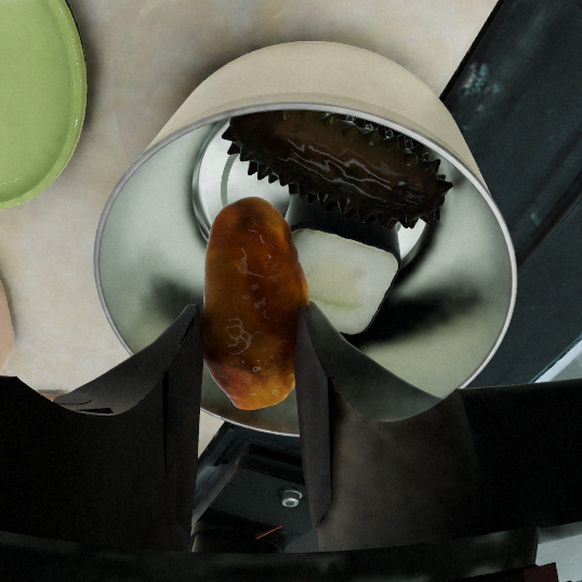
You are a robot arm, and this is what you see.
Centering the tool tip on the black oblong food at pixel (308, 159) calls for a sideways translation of 17 millimeters to the right.
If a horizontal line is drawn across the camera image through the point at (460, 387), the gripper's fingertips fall above it.
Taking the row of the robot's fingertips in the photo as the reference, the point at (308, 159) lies above it.
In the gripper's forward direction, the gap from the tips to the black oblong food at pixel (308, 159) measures 32 millimeters.
